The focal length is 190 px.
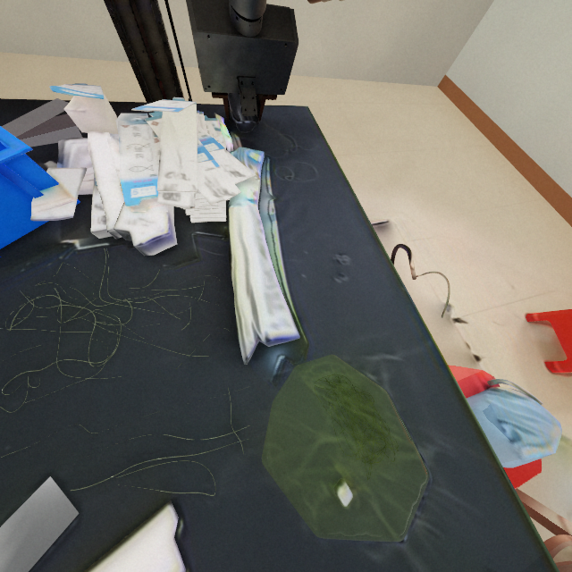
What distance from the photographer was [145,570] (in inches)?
6.24

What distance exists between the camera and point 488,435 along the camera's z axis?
0.453 m

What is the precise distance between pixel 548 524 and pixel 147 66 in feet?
6.317

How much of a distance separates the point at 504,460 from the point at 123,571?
732 mm

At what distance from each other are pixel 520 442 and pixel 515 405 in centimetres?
10.6

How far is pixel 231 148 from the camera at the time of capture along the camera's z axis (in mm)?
349

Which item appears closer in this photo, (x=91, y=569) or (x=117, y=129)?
(x=91, y=569)

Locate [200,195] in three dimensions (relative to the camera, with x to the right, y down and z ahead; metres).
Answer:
(-0.128, -0.137, 0.282)

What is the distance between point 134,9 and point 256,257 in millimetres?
905

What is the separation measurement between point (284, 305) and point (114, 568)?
27.3cm

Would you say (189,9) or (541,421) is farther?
(541,421)

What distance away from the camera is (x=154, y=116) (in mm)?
325

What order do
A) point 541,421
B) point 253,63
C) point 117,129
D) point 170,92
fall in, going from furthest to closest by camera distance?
point 170,92
point 541,421
point 117,129
point 253,63

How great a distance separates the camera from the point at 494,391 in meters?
0.517

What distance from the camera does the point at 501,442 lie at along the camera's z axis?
0.440 m

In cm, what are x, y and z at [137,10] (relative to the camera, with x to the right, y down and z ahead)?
(-43.8, -81.1, 55.0)

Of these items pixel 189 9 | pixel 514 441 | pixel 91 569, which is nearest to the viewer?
pixel 91 569

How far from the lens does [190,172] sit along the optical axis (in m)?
0.279

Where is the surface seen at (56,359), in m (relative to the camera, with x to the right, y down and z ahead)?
(-0.254, 0.082, 0.207)

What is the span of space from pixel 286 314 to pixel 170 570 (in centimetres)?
24.8

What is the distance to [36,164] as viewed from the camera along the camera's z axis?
0.229m

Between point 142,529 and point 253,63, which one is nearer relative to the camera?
point 142,529

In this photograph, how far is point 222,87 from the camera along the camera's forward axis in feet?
1.026
